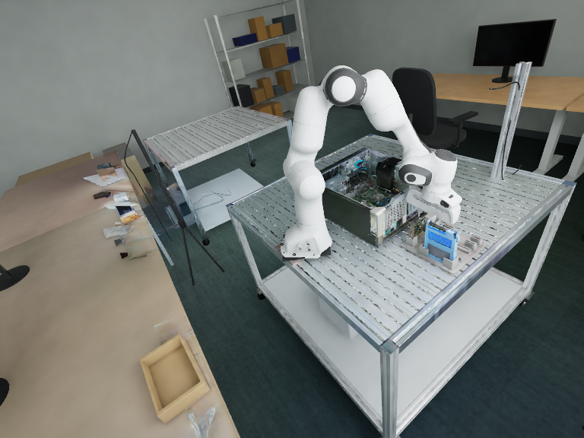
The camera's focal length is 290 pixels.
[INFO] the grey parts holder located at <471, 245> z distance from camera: 108.5 centimetres
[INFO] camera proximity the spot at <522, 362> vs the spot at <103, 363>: the spot at <103, 363>
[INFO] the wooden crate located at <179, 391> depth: 94.6 centimetres
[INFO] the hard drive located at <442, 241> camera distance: 101.7 centimetres
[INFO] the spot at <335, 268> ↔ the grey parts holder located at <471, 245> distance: 50.3 centimetres
